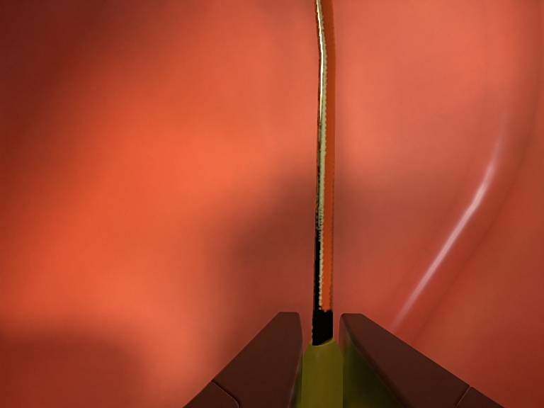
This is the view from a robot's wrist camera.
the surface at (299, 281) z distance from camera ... 14.8 centimeters
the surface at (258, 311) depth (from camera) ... 14.7 centimeters
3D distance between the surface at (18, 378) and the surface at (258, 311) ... 6.0 centimeters
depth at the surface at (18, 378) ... 13.2 centimeters
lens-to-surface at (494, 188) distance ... 15.3 centimeters
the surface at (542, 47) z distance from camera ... 14.3 centimeters
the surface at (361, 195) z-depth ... 14.7 centimeters
